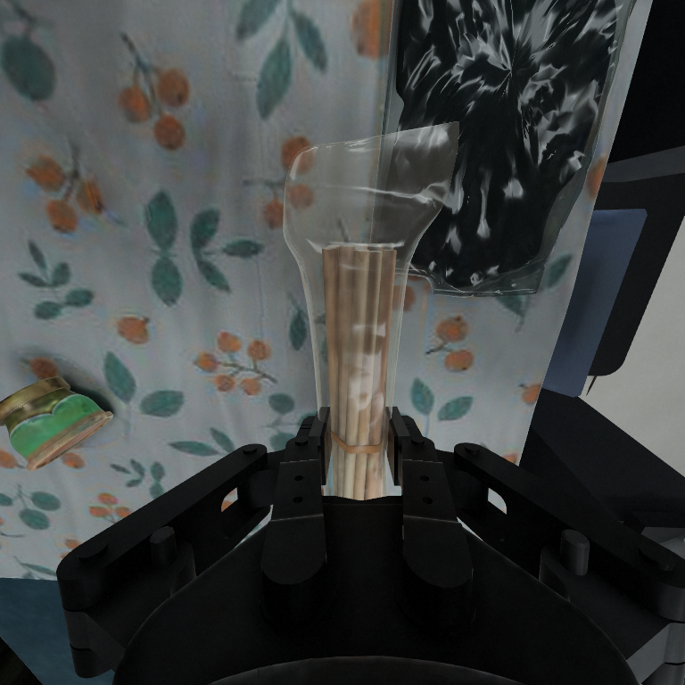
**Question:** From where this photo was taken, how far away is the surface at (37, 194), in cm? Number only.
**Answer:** 20

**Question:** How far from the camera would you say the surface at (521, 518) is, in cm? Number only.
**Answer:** 8

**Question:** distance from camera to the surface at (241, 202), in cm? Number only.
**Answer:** 20

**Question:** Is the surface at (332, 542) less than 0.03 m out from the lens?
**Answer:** Nope.

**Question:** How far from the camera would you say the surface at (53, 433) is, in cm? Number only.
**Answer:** 22

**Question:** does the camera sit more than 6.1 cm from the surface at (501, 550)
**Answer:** Yep.

